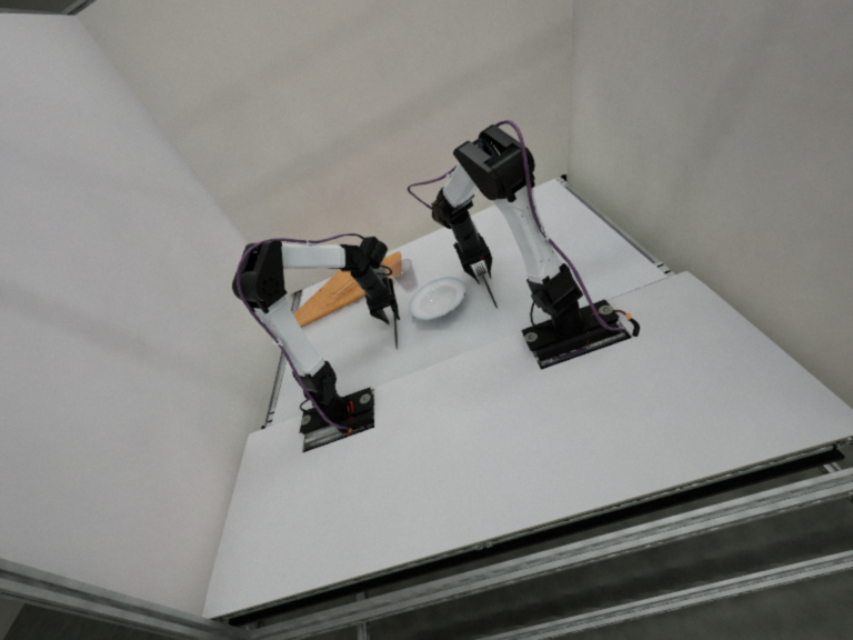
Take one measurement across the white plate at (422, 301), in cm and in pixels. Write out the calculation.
True span ≈ 18.1 cm
Opposite edges: (409, 312), (465, 284)
Span in the image = √((465 - 409)² + (312 - 284)²) = 63 px
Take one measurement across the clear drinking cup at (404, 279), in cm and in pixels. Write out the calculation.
True span ≈ 11.3 cm
Opposite edges: (398, 261), (409, 293)
Span in the image = √((409 - 398)² + (293 - 261)²) = 34 px
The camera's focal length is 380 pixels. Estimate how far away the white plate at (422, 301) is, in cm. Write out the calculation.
Depth = focal length · true span / span in the image = 380 · 18.1 / 63 = 109.2 cm
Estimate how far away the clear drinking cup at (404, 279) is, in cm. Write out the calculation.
Depth = focal length · true span / span in the image = 380 · 11.3 / 34 = 126.3 cm
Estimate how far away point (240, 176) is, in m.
1.34
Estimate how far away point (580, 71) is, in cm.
116.7
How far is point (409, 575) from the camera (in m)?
0.73
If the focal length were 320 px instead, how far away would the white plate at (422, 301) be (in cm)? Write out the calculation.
Depth = focal length · true span / span in the image = 320 · 18.1 / 63 = 91.9 cm
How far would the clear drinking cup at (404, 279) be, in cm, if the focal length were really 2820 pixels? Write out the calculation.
Depth = focal length · true span / span in the image = 2820 · 11.3 / 34 = 937.2 cm
